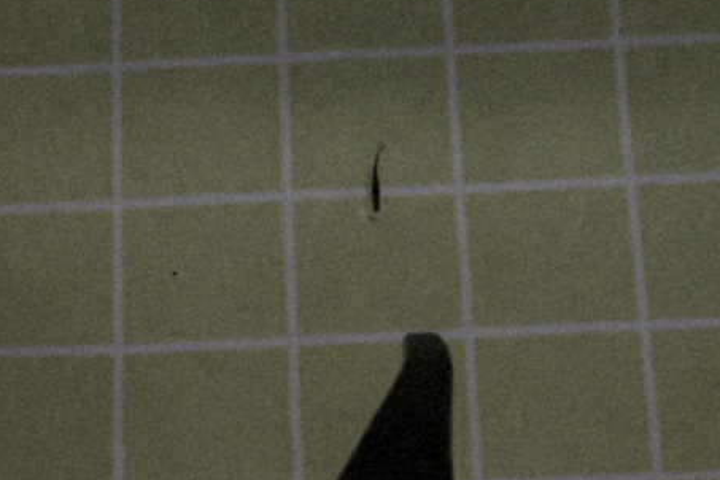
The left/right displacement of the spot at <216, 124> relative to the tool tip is three inches to the left.
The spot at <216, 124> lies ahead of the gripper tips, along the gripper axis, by five inches.
